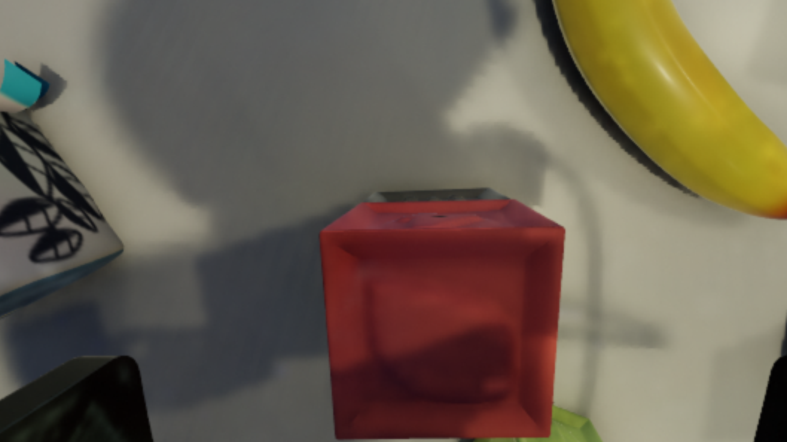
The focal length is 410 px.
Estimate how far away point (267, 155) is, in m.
0.189
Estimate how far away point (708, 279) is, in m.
0.205
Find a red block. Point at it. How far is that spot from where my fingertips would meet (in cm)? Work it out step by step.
Where the fingertips would meet: pixel (450, 370), depth ≈ 7.1 cm
Red block: pixel (453, 314), depth ≈ 9.4 cm
Ahead = object depth − fingertip depth = 9.4 − 7.1 = 2.3 cm
Right of the fingertips ≈ 0.2 cm
Down from the fingertips ≈ -0.6 cm
Distance = √(ahead² + right² + down²) = √(2.3² + 0.2² + (-0.6)²) = 2.4 cm
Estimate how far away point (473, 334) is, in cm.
9.5
